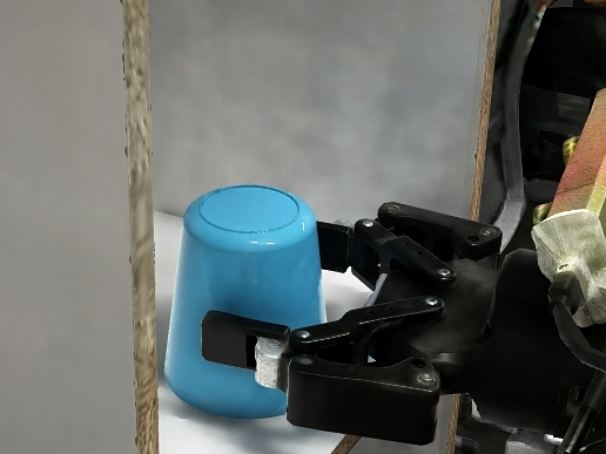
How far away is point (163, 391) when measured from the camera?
0.640 metres

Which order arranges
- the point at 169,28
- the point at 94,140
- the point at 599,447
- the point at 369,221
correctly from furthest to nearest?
1. the point at 169,28
2. the point at 369,221
3. the point at 599,447
4. the point at 94,140

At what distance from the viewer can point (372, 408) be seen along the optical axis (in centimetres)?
55.3

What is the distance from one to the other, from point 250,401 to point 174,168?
0.636 ft

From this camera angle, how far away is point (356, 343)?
1.903 ft

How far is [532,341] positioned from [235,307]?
12.5 centimetres

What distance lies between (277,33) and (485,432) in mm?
1837

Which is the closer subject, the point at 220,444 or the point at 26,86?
the point at 26,86

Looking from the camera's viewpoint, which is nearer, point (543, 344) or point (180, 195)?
point (543, 344)

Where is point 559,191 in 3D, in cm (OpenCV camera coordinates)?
(9.3, -1.3, 52.0)

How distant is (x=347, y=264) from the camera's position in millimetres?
664

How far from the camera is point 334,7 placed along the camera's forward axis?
689 millimetres

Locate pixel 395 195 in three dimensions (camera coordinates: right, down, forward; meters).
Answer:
(0.046, -0.016, 0.717)

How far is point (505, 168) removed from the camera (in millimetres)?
2050

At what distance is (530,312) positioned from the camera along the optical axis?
56.7cm

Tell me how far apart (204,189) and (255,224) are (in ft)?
0.559

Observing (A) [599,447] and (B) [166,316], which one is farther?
(B) [166,316]

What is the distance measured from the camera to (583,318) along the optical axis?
0.504 meters

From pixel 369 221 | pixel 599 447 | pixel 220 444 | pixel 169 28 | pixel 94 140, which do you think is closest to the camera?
pixel 94 140

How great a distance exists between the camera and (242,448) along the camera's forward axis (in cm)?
60.4

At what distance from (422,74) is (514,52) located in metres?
1.246

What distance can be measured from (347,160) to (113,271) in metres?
0.321

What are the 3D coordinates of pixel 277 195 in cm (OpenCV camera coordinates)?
(-1.1, -1.4, 62.9)
